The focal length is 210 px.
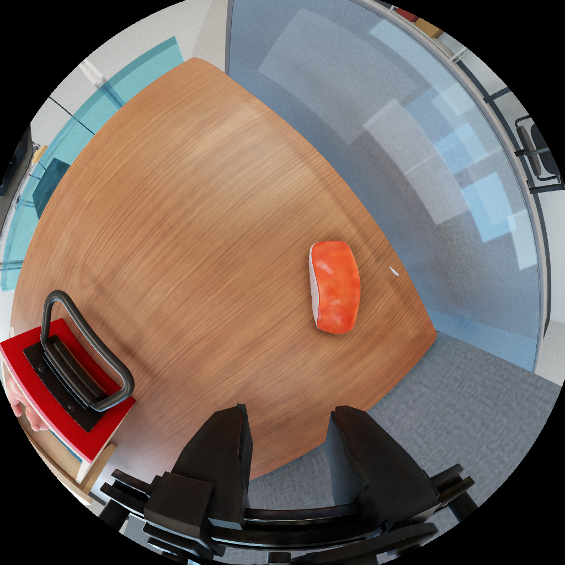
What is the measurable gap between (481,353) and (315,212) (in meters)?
0.19

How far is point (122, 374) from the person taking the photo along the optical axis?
0.318 feet

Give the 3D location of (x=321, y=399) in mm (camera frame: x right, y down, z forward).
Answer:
(34, 102, 157)

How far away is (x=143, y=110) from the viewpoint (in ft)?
0.36

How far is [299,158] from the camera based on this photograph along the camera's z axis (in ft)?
0.43

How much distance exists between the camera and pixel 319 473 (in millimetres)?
136

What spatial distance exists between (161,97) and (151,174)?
0.09m

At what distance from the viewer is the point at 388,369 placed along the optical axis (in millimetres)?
163

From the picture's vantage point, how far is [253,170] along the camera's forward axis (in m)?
0.13

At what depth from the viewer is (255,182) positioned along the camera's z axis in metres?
0.13

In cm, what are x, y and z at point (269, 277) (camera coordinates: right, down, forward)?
(-0.9, -0.4, 14.0)

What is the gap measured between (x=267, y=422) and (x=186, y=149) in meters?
0.24

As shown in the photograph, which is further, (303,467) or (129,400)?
(303,467)

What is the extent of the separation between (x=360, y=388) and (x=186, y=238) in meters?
0.19

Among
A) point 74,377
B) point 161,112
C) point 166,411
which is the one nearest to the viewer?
point 74,377

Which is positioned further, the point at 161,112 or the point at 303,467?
the point at 303,467

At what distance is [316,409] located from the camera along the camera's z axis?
0.520ft
